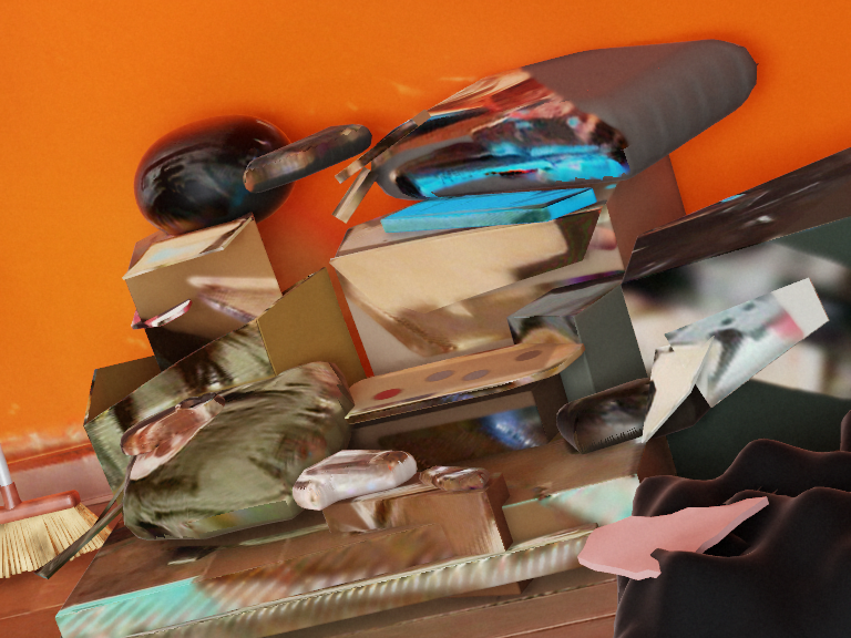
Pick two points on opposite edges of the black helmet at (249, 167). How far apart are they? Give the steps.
Actual span ≈ 35.2 cm
Edges: (134, 185), (366, 149)
Span in pixels = √((366 − 134)² + (185 − 149)²) = 235 px
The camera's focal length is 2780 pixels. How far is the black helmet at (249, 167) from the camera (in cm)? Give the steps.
Depth = focal length × actual span / span in pixels = 2780 × 35.2 / 235 = 416.4 cm
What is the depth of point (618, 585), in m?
3.455
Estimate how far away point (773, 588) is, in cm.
321.3
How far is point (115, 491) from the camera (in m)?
4.093
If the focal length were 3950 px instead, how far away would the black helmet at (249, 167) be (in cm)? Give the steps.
Depth = focal length × actual span / span in pixels = 3950 × 35.2 / 235 = 591.7 cm
